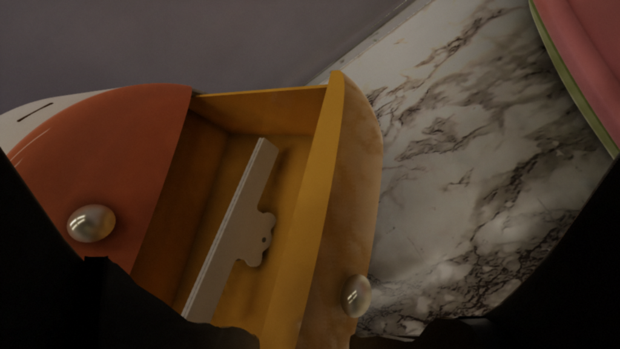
Please verify whether the lens is less than 60 cm from point (x=170, y=14).
(A) Yes (B) No
Answer: A
From the camera, how far is point (x=327, y=49)?
(A) 313.5 cm (B) 38.8 cm (C) 156.2 cm (D) 77.8 cm
Answer: B
Given 40 cm, is point (x=451, y=301) nearer the camera than that?
(A) Yes (B) No
Answer: A
nearer the camera? point (x=578, y=230) or point (x=483, y=132)
(A) point (x=483, y=132) (B) point (x=578, y=230)
Answer: B
